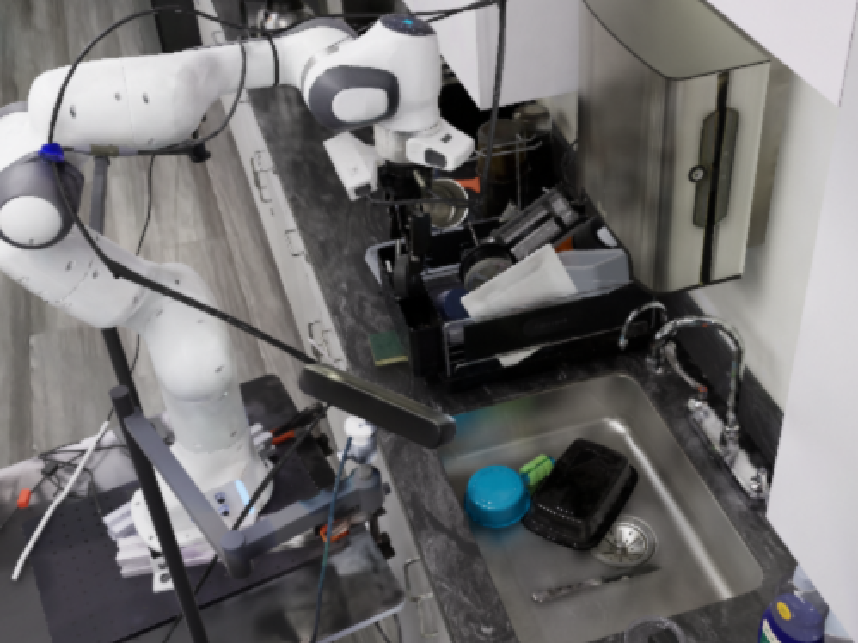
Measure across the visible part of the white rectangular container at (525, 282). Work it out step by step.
True span ≈ 17.2 cm
Opposite edges: (478, 316), (563, 267)
Apparent span = √((563 - 478)² + (316 - 267)²) = 98 px
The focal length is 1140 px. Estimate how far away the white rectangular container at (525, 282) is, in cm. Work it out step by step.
Distance = focal length · true span / apparent span = 1140 · 17.2 / 98 = 200.1 cm
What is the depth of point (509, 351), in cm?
203.7
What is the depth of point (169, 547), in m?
1.450
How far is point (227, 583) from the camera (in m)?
1.745
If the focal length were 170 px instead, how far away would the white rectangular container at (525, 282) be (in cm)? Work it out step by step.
Distance = focal length · true span / apparent span = 170 · 17.2 / 98 = 29.8 cm
